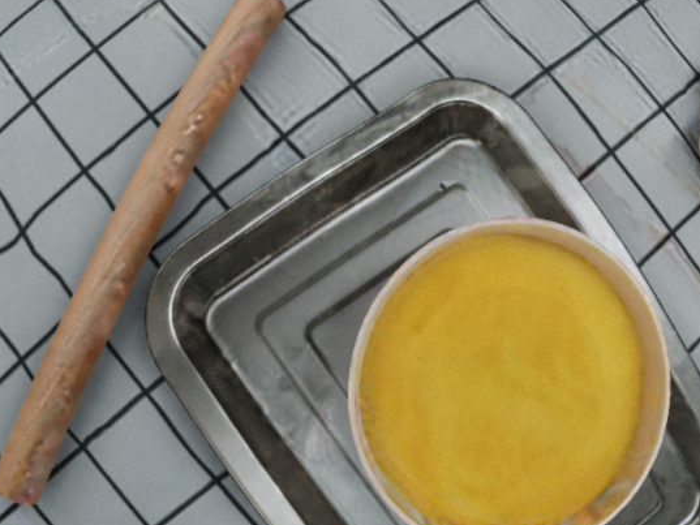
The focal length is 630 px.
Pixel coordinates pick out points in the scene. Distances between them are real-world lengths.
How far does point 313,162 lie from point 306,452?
4.64 inches

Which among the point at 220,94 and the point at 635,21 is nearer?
the point at 220,94

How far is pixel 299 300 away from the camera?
259mm

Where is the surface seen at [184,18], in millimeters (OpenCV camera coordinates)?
(-76, -115, 275)

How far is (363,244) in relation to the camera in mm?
263

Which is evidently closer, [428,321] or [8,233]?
[428,321]

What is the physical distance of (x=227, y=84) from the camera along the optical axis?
0.248m

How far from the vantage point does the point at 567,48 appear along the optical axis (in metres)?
0.280

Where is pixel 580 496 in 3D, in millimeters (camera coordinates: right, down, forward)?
(86, 85, 212)

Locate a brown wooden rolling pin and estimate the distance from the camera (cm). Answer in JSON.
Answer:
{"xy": [170, 175], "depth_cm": 24.2}

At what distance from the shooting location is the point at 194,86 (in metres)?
0.245

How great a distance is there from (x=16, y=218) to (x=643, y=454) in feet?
0.914

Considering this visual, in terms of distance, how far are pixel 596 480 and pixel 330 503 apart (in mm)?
108

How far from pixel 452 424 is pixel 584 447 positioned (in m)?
0.052

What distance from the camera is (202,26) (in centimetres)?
27.5

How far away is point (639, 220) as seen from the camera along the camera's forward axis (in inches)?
10.68

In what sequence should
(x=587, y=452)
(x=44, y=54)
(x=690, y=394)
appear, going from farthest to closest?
1. (x=44, y=54)
2. (x=690, y=394)
3. (x=587, y=452)

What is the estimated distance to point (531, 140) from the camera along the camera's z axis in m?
0.258
